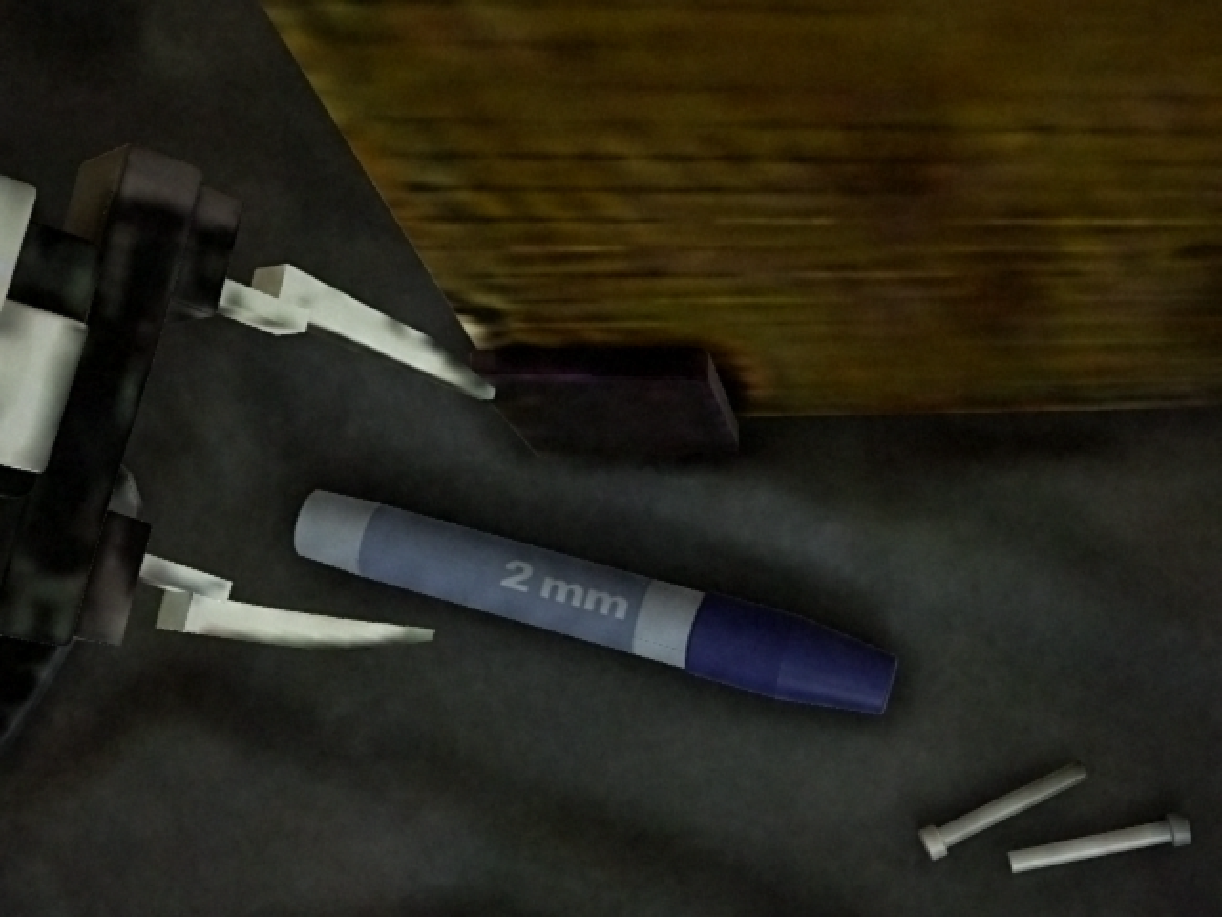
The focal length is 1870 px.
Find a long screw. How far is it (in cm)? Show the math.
Position in the image: (1070, 853)
Endpoints: (1008, 856), (1189, 827)
Span in the image = sqrt((1189 - 1008)^2 + (856 - 827)^2) = 183 px
Actual span: about 3.6 cm
Distance = focal length * actual span / span in the image = 1870 * 3.6 / 183 = 36.8 cm
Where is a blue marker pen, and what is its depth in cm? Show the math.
Position in the image: (413, 554)
Endpoints: (298, 516), (891, 686)
Span in the image = sqrt((891 - 298)^2 + (686 - 516)^2) = 617 px
Actual span: about 13.2 cm
Distance = focal length * actual span / span in the image = 1870 * 13.2 / 617 = 40.0 cm
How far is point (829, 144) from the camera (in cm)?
28.2
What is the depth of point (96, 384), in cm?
31.5
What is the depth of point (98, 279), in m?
0.314
